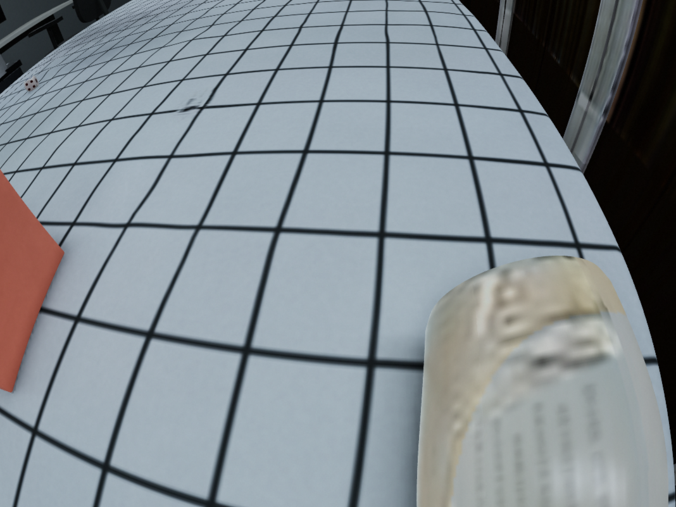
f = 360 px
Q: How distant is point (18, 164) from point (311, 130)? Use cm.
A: about 22.2 centimetres
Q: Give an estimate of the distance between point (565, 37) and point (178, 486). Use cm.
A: about 52.1 centimetres
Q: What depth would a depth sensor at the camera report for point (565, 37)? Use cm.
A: about 33.0 centimetres
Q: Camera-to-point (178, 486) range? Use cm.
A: about 7.7 centimetres
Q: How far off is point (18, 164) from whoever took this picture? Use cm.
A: about 18.8 centimetres
